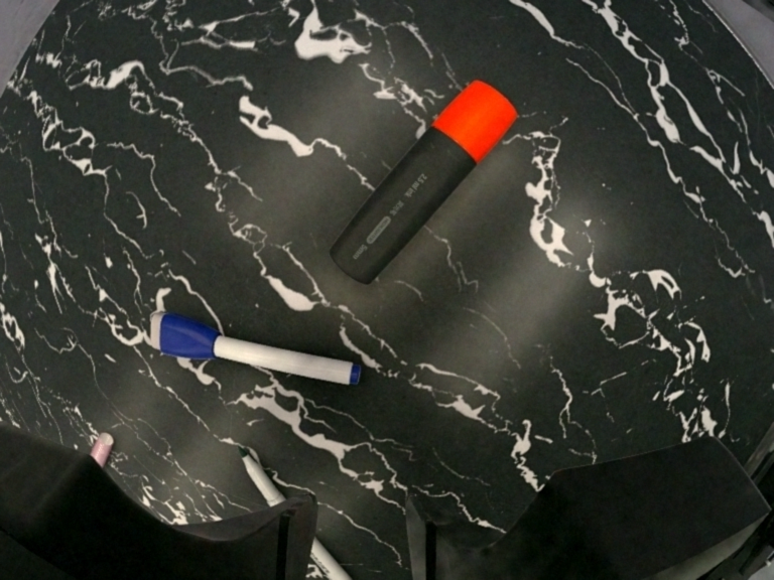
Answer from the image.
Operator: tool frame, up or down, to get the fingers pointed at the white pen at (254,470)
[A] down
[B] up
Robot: [A] down
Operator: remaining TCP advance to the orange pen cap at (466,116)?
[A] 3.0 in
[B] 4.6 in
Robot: [A] 3.0 in
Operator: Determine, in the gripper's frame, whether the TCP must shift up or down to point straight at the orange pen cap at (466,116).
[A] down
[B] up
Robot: [B] up
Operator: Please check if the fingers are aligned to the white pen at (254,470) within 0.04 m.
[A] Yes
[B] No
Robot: [B] No
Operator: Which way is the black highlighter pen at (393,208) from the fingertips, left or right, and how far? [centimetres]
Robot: 1.1 cm right
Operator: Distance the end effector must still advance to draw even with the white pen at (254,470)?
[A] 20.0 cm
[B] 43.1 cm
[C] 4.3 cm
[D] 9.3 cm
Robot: [C] 4.3 cm
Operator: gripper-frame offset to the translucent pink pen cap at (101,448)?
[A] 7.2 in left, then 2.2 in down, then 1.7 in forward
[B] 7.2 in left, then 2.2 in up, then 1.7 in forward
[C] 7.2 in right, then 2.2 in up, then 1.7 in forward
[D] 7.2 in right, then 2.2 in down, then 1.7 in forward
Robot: [A] 7.2 in left, then 2.2 in down, then 1.7 in forward
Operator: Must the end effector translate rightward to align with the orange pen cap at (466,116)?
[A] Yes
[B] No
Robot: [A] Yes
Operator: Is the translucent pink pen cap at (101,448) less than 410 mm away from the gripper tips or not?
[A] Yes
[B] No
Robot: [A] Yes
